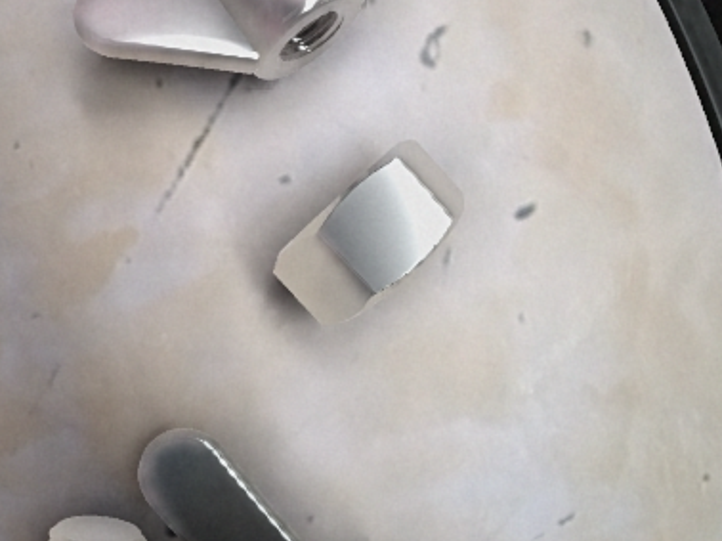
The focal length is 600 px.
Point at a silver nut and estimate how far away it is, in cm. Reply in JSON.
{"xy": [375, 251], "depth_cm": 6.8}
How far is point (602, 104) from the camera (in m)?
0.09
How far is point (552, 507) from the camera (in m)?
0.09
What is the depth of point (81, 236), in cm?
9.2
